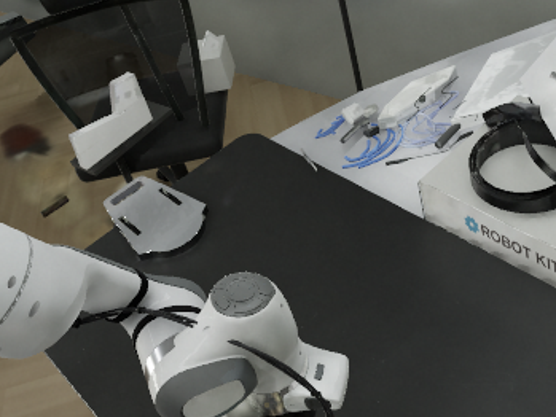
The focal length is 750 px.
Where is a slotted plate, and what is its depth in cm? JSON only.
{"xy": [180, 234], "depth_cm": 160.2}
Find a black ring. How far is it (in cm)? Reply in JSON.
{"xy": [505, 116], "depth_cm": 147.3}
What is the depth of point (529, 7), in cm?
231.5
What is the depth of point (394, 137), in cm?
175.2
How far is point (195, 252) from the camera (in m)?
1.579
